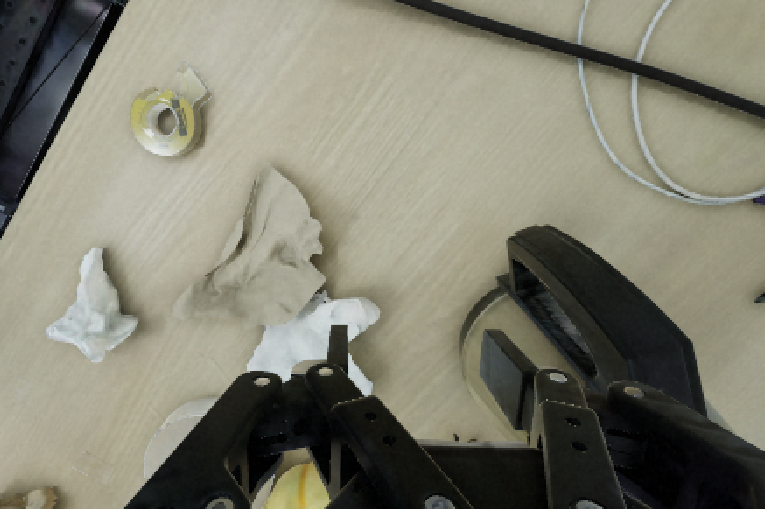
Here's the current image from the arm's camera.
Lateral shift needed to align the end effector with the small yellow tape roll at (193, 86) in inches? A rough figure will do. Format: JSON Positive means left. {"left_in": 6}
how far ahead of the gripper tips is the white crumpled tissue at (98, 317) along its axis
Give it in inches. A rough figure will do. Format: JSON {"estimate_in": 7}
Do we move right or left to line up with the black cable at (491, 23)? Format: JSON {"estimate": "right"}
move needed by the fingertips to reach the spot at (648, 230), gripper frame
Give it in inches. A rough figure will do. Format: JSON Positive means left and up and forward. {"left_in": -9, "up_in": 1, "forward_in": 7}
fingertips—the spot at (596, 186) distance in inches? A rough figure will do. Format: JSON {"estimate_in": 11}
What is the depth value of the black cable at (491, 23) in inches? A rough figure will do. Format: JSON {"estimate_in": 12}
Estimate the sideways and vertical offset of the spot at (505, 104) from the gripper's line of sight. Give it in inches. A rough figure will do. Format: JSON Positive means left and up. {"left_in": -4, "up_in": 5}
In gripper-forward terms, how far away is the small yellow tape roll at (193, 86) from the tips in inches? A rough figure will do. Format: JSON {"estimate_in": 7}
